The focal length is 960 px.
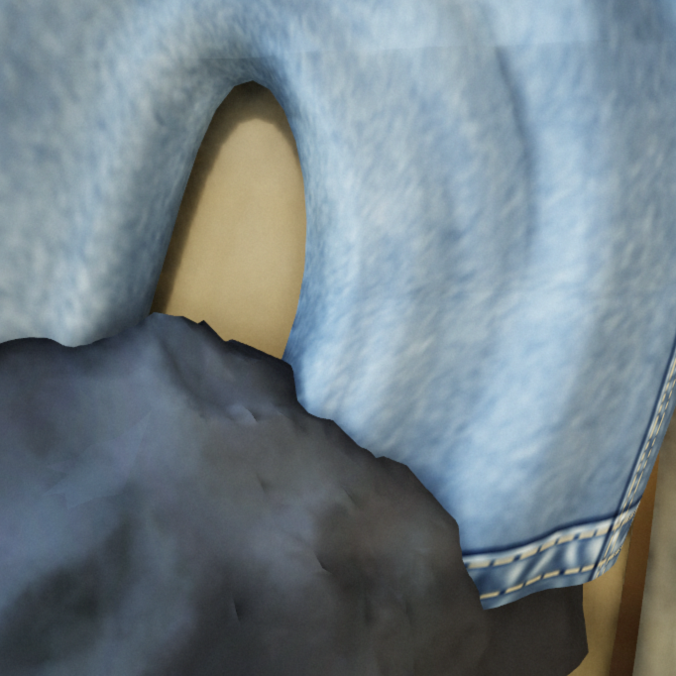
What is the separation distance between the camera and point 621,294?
0.196 meters

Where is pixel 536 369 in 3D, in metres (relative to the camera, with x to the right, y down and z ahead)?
(0.041, 0.006, 0.197)

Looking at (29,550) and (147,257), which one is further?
(147,257)

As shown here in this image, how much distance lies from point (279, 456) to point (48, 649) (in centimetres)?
5.7

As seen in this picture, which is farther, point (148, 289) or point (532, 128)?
point (148, 289)

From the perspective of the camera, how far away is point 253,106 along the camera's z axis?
0.233 meters

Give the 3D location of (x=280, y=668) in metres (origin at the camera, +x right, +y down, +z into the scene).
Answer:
(-0.011, 0.063, 0.183)

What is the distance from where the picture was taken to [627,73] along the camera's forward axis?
18.7cm

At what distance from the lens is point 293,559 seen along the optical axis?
18.1 cm

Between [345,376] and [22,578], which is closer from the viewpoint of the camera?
[22,578]

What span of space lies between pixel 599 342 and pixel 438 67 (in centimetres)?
6.3

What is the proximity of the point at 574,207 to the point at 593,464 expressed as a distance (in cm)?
5.5

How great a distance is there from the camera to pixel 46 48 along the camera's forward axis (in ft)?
0.613

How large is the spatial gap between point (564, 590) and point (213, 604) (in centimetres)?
10.4

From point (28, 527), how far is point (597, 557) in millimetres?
119

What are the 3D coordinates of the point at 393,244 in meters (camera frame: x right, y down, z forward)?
(0.011, -0.019, 0.196)

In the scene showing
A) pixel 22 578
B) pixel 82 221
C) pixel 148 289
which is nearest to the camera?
pixel 22 578

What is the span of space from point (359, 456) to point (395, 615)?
0.032m

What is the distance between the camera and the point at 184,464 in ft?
0.608

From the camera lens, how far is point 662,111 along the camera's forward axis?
0.632ft

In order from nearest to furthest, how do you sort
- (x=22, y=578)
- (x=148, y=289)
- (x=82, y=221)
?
(x=22, y=578), (x=82, y=221), (x=148, y=289)

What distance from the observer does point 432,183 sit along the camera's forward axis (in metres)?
0.195

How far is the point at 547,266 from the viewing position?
0.198 m
